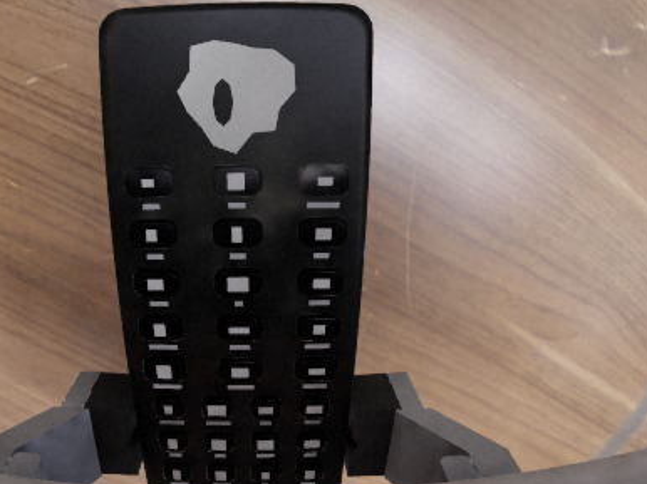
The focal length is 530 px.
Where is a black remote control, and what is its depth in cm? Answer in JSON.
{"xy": [205, 128], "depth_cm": 8.5}
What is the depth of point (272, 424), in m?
0.105
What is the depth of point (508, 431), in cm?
29.7
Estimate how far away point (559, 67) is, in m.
0.230
